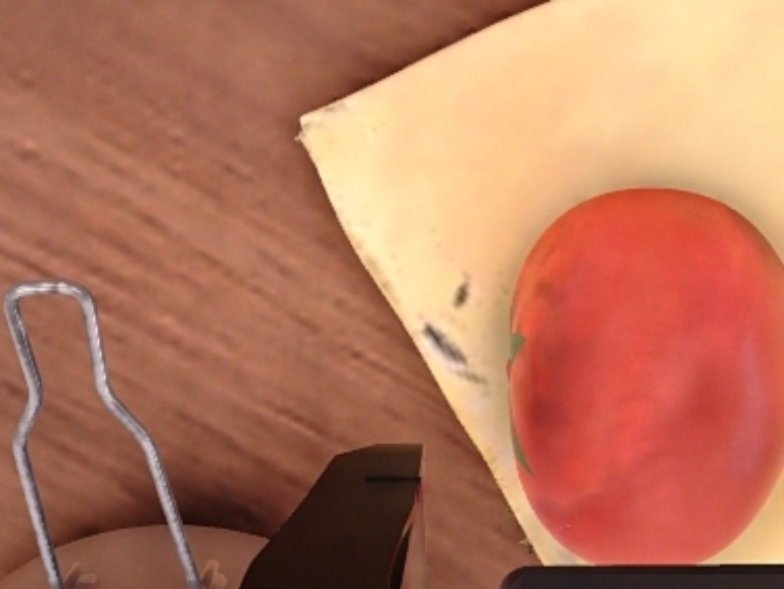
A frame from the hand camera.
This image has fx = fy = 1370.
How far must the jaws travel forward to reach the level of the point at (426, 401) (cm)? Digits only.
4
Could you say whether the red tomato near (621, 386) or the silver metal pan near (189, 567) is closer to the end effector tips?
red tomato
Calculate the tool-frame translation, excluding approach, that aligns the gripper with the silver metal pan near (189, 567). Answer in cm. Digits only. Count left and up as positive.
+6, -2
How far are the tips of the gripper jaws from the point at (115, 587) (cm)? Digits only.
8
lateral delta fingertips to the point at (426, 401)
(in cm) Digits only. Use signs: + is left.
+3
